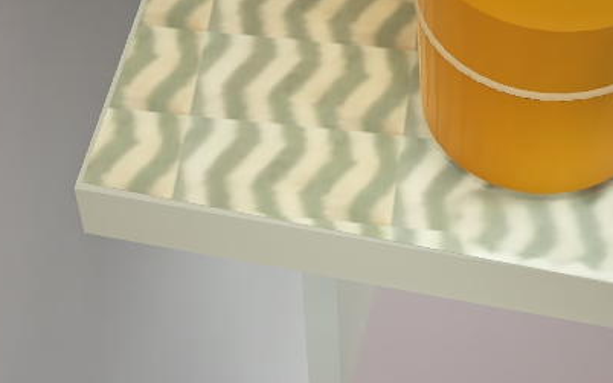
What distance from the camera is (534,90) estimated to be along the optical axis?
0.679 meters

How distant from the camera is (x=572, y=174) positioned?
724mm

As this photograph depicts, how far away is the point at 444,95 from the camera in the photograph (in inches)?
28.16

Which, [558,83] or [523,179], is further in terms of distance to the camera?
[523,179]

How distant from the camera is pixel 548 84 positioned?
675 millimetres

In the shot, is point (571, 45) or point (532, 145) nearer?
point (571, 45)

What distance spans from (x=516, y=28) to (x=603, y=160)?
0.300 feet

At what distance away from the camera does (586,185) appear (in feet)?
2.407

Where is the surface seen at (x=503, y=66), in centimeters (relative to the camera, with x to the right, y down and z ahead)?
(6.6, -4.2, 67.3)

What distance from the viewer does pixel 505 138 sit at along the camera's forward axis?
2.325ft

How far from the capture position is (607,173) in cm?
73.3

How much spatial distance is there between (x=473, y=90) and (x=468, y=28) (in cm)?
3.4

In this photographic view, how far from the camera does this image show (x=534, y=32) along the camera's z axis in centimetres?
65.1

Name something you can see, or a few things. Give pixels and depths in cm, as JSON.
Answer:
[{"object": "orange jar", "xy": [517, 160], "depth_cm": 71.8}]

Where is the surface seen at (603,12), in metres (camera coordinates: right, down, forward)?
(0.096, -0.058, 0.649)

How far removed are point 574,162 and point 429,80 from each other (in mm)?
60

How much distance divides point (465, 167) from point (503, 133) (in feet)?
0.121
